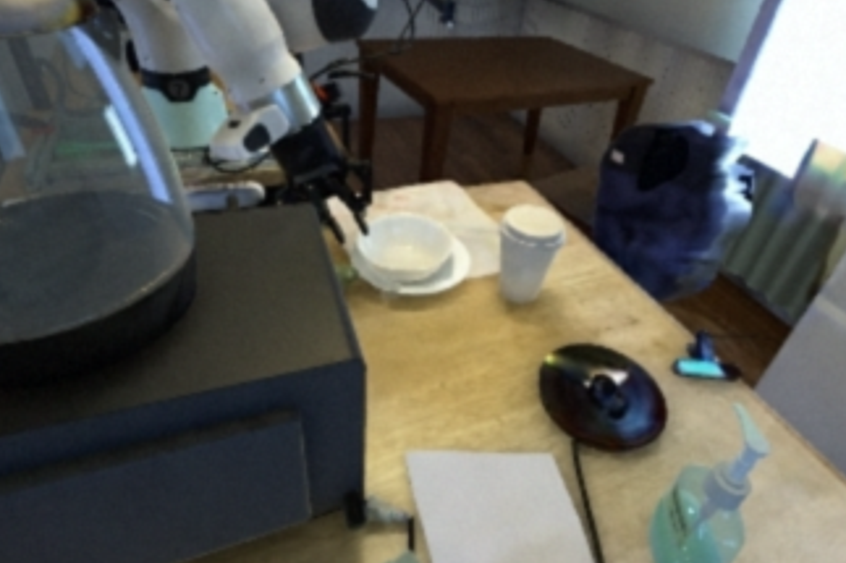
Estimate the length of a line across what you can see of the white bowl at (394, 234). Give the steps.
Real size ≈ 13.9 cm
Edge pixels: (356, 246), (453, 246)
Size in pixels = 453 - 356 = 97 px
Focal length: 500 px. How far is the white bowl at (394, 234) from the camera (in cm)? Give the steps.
Distance from the camera = focal length × real size / size in pixels = 500 × 13.9 / 97 = 71.6 cm
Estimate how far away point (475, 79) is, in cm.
210.8
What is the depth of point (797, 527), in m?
0.483
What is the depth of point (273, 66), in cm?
52.8
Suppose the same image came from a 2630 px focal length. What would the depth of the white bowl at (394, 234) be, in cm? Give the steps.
Distance from the camera = focal length × real size / size in pixels = 2630 × 13.9 / 97 = 376.9 cm
